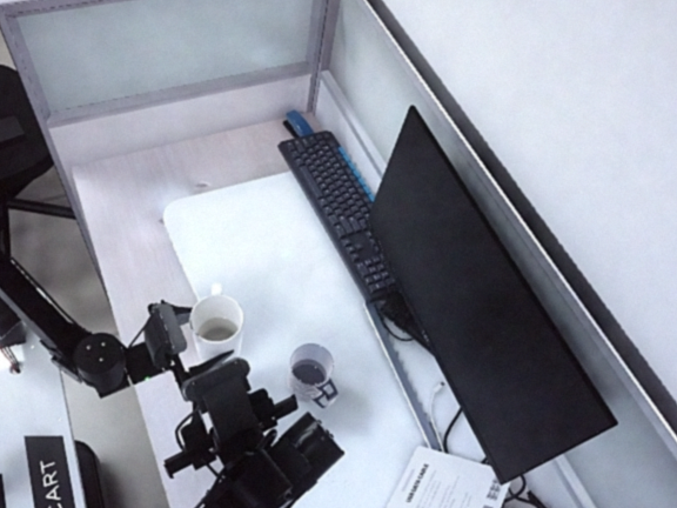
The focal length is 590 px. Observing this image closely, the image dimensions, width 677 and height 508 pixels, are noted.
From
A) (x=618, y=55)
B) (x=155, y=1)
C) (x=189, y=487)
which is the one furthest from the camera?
(x=155, y=1)

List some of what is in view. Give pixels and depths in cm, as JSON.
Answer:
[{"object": "white cup", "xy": [210, 322], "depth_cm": 98.8}, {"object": "translucent cup", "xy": [313, 359], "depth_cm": 108.9}, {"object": "black monitor", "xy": [442, 224], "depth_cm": 93.9}, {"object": "blue stapler", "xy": [297, 120], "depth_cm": 146.1}]

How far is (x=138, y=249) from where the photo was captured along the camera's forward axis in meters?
1.26

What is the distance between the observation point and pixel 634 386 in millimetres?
784

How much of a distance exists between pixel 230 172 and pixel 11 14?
21.65 inches

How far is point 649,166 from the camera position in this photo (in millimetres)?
704

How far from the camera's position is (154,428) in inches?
42.27

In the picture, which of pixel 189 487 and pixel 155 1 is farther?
pixel 155 1

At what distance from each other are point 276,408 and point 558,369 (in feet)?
1.20

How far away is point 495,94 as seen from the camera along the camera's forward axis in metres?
0.92

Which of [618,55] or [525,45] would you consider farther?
[525,45]

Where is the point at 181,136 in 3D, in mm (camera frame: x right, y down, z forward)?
(-379, -283, 1420)

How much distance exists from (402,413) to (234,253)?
1.519 ft

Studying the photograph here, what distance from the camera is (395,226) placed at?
108.8 centimetres

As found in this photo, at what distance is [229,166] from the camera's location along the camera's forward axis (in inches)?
55.63

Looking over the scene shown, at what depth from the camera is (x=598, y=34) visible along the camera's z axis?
0.71 meters

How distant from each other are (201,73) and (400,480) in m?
0.93

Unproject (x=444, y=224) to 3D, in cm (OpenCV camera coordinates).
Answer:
(16.7, -4.7, 93.2)
